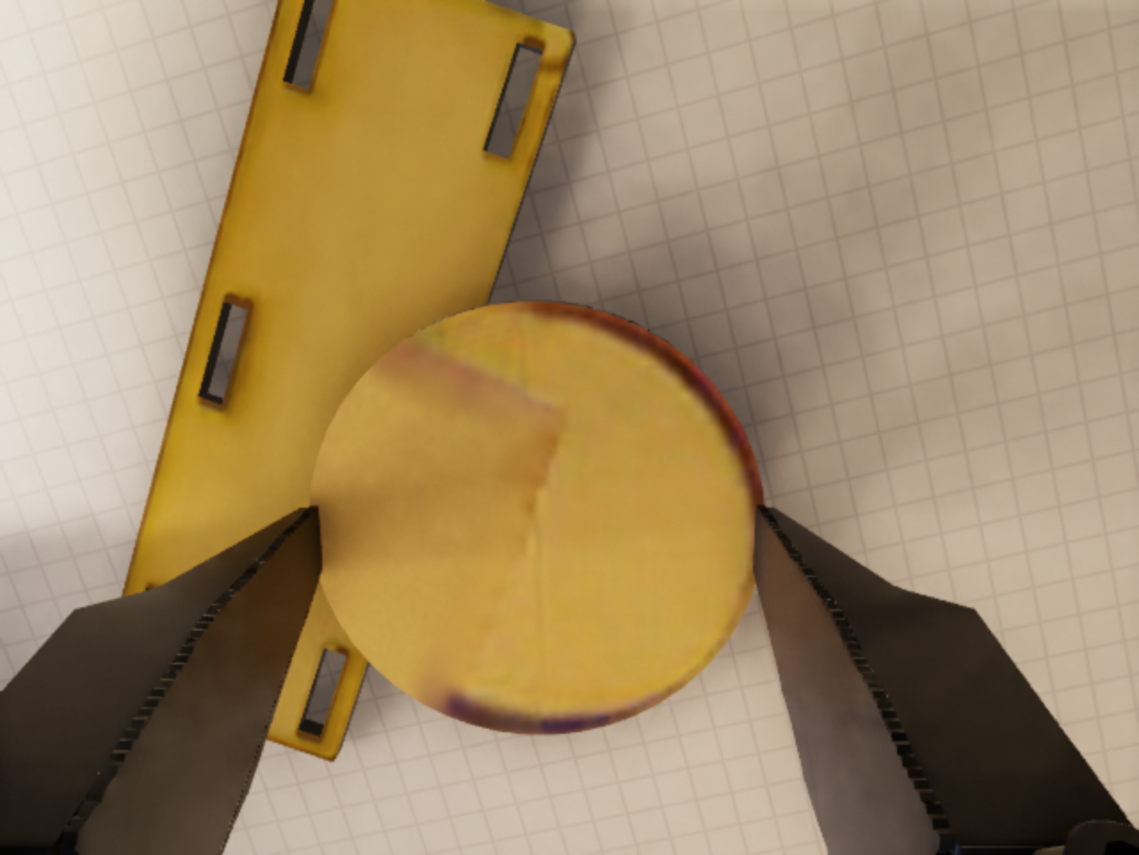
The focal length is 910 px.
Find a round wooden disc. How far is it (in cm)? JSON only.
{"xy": [486, 480], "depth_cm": 11.1}
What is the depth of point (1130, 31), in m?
0.107
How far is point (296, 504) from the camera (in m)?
0.121
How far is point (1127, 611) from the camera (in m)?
0.121
